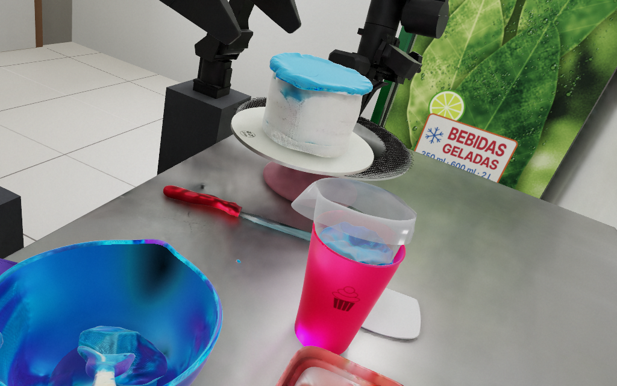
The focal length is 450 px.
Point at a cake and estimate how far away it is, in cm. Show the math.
Position in the image: (299, 113)
Endpoints: (267, 91), (357, 118)
Size in the image = sqrt((357 - 267)^2 + (118 - 91)^2) = 94 px
Physical size: about 12.7 cm
Distance from the camera = focal length * physical size / size in the image = 450 * 12.7 / 94 = 60.8 cm
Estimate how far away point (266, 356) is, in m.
0.427
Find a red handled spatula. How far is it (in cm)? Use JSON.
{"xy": [209, 199], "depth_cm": 61.1}
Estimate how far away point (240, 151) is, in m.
0.794
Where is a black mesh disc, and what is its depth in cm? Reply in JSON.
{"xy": [380, 152], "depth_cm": 68.9}
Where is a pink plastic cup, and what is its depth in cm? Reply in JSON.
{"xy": [327, 310], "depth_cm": 40.9}
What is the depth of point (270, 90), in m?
0.603
